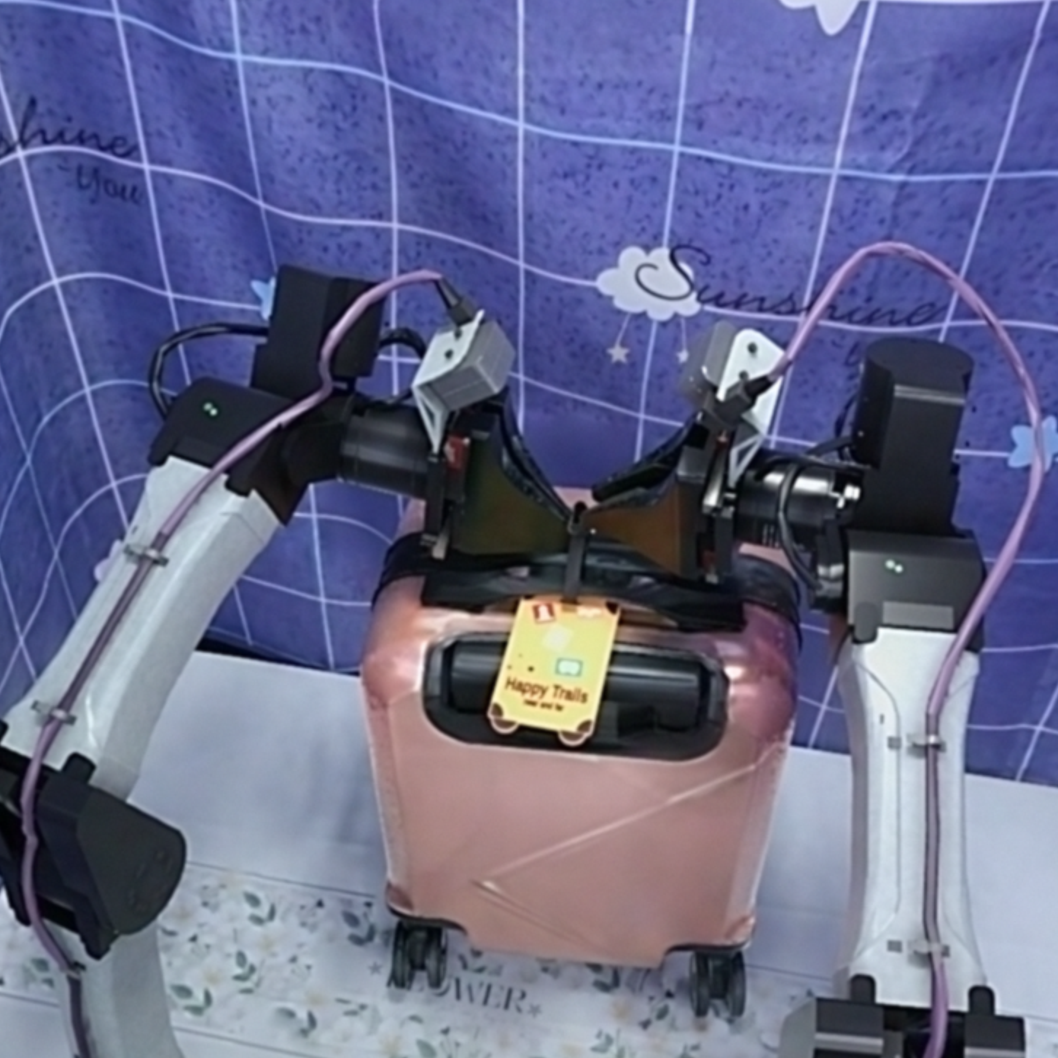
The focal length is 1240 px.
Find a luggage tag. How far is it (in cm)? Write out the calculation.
Location: (570, 647)
Edges: (517, 610), (614, 635)
Apparent span = √((614 − 517)² + (635 − 610)²) = 100 px
Real span ≈ 6.6 cm
Distance = focal length × real span ÷ apparent span = 1240 × 6.6 ÷ 100 = 81.8 cm
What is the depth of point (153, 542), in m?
0.662
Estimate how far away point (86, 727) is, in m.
0.633
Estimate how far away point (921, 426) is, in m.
0.631
